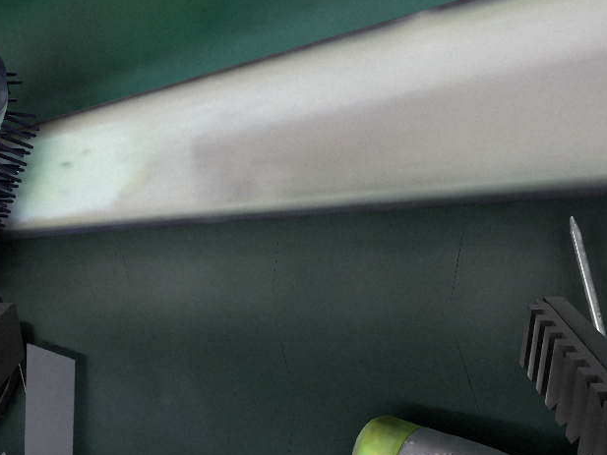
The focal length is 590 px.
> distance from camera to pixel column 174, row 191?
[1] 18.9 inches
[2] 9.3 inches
2
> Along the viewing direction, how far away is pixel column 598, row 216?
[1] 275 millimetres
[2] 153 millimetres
2
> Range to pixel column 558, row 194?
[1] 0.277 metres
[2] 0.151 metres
2
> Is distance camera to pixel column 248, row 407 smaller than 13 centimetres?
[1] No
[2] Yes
1
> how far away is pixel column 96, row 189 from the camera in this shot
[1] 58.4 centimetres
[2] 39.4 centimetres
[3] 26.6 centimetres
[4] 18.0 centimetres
3
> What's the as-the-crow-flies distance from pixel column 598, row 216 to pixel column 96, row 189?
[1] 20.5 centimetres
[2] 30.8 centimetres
1
